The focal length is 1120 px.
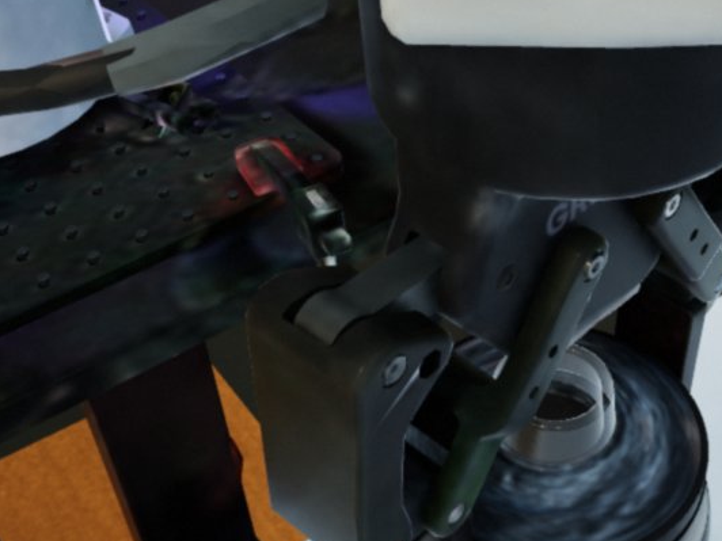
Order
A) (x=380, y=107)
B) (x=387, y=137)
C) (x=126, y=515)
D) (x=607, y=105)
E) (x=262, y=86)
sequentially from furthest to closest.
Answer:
(x=126, y=515)
(x=262, y=86)
(x=387, y=137)
(x=380, y=107)
(x=607, y=105)

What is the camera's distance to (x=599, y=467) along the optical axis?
10.03 inches

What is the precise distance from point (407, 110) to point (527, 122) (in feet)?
0.074

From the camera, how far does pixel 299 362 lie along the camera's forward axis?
0.184 metres

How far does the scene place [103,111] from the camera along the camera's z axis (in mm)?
646

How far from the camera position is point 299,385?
0.615 ft

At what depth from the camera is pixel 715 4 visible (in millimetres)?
99

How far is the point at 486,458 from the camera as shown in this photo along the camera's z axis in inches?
8.70

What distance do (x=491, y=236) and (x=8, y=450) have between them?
4.919 feet

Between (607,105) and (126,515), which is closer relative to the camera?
(607,105)

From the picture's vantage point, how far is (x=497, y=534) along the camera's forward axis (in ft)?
0.811

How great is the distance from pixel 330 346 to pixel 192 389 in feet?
1.646

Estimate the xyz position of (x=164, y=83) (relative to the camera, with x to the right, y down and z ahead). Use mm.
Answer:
(-24, -23, 140)

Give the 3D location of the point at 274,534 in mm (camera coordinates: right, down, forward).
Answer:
(-110, 338, 1429)

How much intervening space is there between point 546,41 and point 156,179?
503 millimetres

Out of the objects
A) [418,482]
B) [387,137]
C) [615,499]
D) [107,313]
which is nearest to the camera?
[418,482]

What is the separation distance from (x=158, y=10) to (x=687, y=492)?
56.5 centimetres

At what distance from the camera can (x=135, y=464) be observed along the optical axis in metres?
0.674

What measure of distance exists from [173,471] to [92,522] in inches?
32.72

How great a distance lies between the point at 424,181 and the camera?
190 millimetres

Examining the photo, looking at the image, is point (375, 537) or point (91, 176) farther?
point (91, 176)

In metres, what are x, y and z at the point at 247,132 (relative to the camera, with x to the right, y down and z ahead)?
(-0.061, -0.075, 0.618)

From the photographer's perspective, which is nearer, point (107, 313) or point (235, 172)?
point (107, 313)
